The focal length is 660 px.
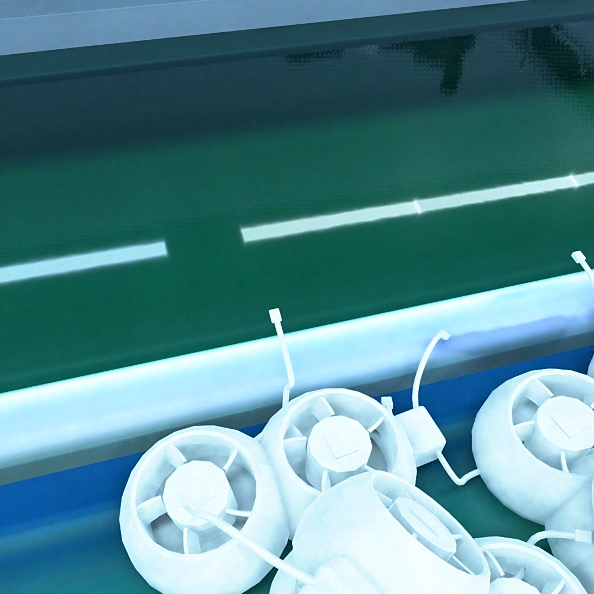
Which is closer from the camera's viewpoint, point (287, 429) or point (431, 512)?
point (431, 512)

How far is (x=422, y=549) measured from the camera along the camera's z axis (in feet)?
0.643

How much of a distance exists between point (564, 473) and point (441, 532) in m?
0.068

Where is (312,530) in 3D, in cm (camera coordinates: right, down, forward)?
(0.5, 7.5, 21.2)

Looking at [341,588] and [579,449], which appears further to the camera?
[579,449]

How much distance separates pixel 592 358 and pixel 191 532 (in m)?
0.207

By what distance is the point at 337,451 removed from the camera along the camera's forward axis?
0.830ft

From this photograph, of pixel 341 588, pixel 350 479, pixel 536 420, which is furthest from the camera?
pixel 536 420

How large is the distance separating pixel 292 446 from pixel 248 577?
51 mm

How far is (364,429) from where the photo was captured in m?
0.262

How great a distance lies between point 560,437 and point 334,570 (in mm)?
126

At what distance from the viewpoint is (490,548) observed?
23.4 cm

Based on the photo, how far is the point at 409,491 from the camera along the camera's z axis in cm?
24.2

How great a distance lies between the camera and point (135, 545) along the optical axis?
0.772ft

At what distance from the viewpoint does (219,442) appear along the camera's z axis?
0.843 ft

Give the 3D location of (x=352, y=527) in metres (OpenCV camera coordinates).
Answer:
(0.017, 0.071, 0.203)

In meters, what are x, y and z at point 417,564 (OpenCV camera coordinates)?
(0.035, 0.079, 0.194)

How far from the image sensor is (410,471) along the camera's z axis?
0.849 ft

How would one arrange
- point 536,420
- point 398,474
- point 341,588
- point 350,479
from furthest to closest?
point 536,420 → point 398,474 → point 350,479 → point 341,588

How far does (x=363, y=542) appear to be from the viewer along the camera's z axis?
0.199 metres

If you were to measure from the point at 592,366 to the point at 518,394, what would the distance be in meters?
0.055

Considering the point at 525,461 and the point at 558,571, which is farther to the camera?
the point at 525,461
